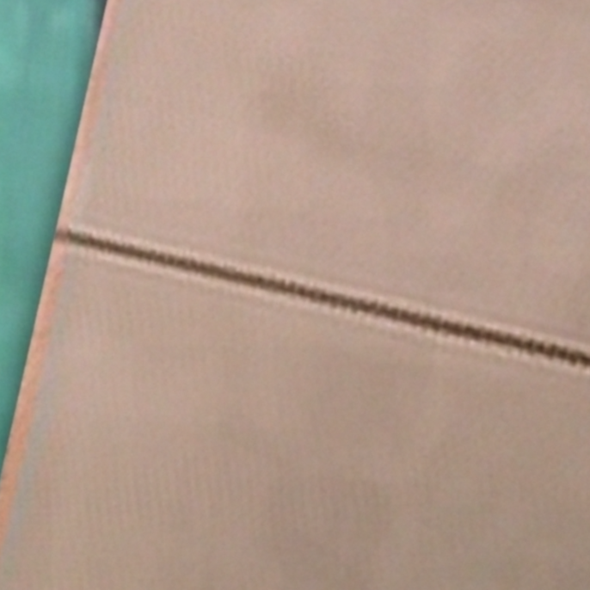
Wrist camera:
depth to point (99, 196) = 20cm
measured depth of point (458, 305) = 18cm
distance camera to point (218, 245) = 19cm
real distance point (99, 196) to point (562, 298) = 8cm
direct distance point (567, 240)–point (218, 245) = 6cm
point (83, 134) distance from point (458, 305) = 7cm
